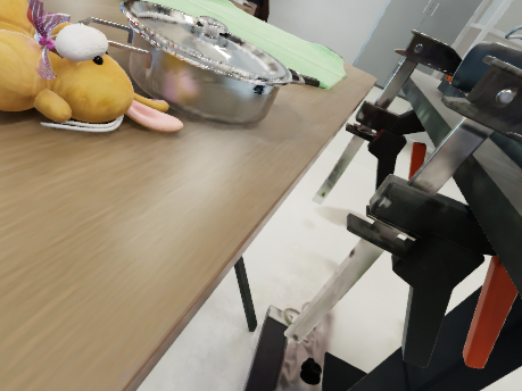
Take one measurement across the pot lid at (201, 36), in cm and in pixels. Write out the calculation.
Actual span ~ 9.5 cm
Endpoints: (121, 2), (285, 72)
Span in pixels = sqrt((285 - 121)**2 + (72 - 2)**2) = 178 px
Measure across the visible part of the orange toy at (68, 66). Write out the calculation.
Actual span ~ 3.7 cm
Endpoints: (41, 112), (92, 27)
Span in pixels = sqrt((92 - 41)**2 + (112 - 27)**2) = 99 px
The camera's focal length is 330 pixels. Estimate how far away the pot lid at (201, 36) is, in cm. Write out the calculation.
Depth = focal length * actual span / span in pixels = 330 * 9.5 / 178 = 17.6 cm
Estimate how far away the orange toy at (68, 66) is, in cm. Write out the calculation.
Depth = focal length * actual span / span in pixels = 330 * 3.7 / 99 = 12.3 cm
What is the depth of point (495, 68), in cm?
16.6
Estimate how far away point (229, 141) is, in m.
0.173
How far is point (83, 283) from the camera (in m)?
0.083
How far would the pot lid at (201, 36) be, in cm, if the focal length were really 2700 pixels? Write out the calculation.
Depth = focal length * actual span / span in pixels = 2700 * 9.5 / 178 = 144.1 cm
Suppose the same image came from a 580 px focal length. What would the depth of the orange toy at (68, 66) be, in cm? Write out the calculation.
Depth = focal length * actual span / span in pixels = 580 * 3.7 / 99 = 21.7 cm
